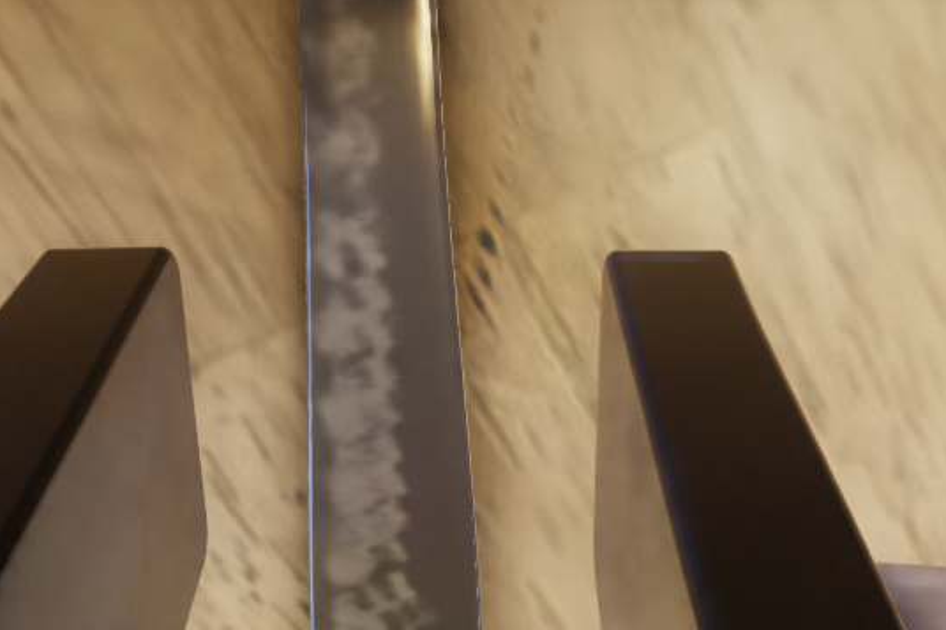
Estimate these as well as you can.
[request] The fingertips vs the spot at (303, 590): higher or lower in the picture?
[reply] In the picture, the fingertips appear higher than the spot at (303, 590).
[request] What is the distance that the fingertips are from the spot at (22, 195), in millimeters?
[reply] Right now, the spot at (22, 195) is 50mm from the gripper tips.
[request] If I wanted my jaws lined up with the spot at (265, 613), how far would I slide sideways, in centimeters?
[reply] For the fingers to line up with the spot at (265, 613), the hand should shift 1.6cm to the left.
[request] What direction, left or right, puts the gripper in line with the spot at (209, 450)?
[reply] For alignment with the spot at (209, 450), the direction of travel is left.
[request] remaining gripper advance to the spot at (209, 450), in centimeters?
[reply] Along the gripper's pointing direction, the spot at (209, 450) lies ahead of the fingertips by 3.7cm.
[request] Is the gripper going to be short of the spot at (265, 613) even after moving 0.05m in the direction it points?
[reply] nope
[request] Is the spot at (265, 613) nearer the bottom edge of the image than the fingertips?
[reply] Yep.
